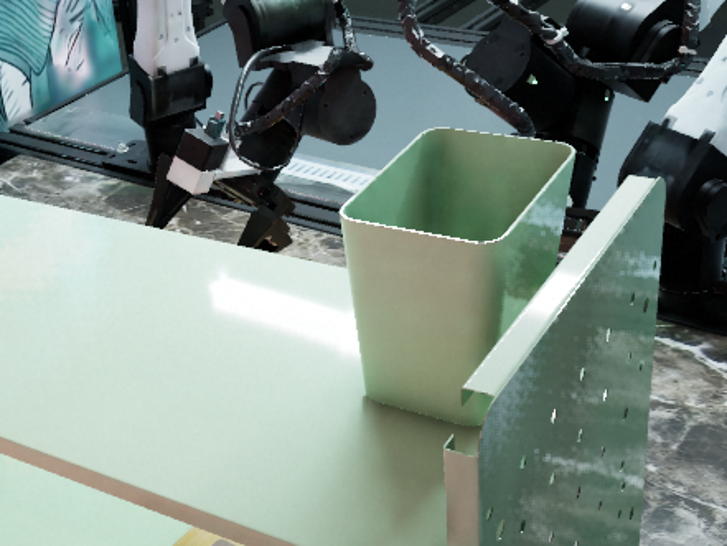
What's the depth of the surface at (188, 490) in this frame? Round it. 48 centimetres.
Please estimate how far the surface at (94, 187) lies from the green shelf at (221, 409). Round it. 91 centimetres.
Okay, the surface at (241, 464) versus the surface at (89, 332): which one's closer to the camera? The surface at (241, 464).
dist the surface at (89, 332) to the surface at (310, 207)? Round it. 73 centimetres.
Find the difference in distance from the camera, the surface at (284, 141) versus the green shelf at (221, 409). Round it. 53 centimetres.
